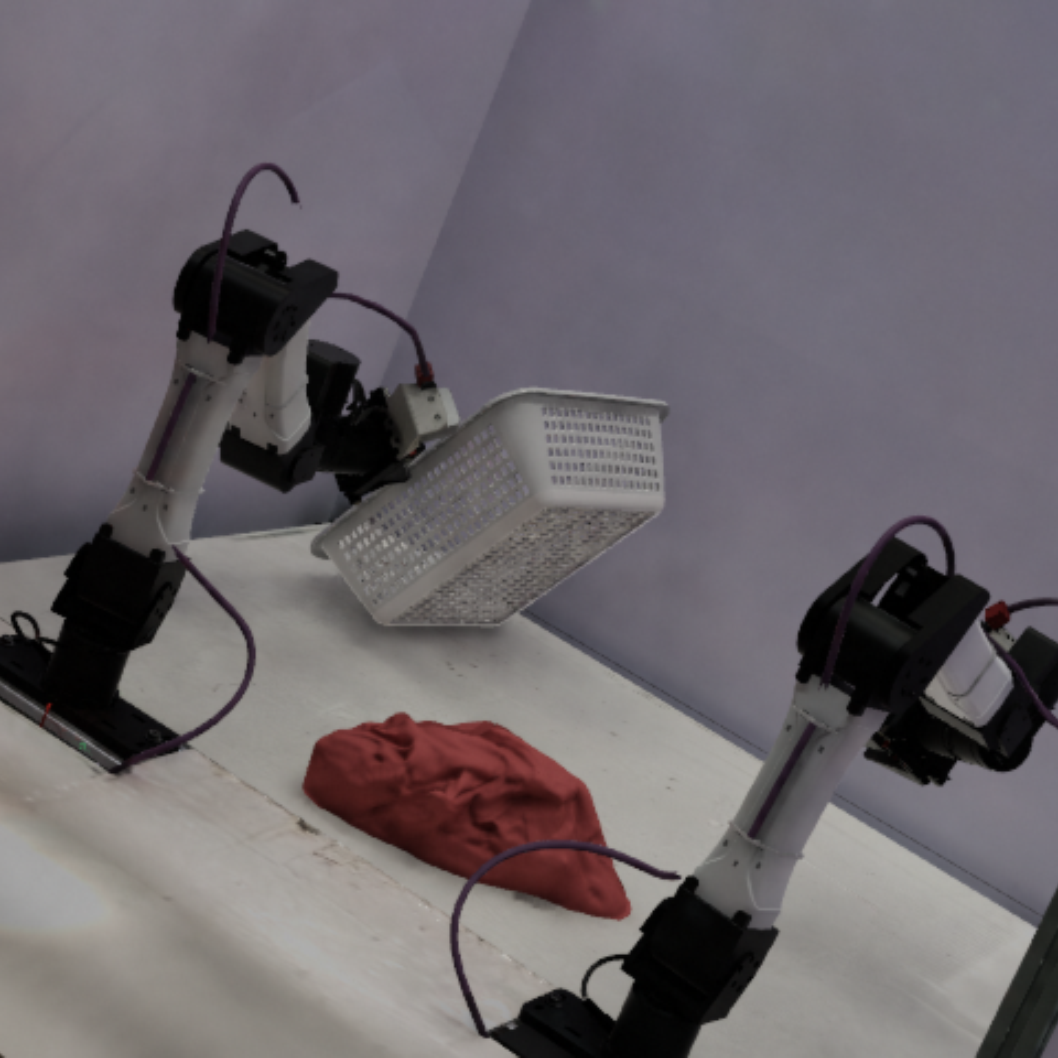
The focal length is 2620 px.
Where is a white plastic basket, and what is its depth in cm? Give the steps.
Position in the image: (439, 594)
Opposite edges: (363, 605), (654, 401)
Span in the image = √((654 - 363)² + (605 - 401)²) = 355 px
True span ≈ 37.8 cm
Depth = focal length × true span / span in the image = 2620 × 37.8 / 355 = 279.0 cm
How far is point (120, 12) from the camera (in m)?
2.357
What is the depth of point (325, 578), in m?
2.825
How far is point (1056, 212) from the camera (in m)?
2.652
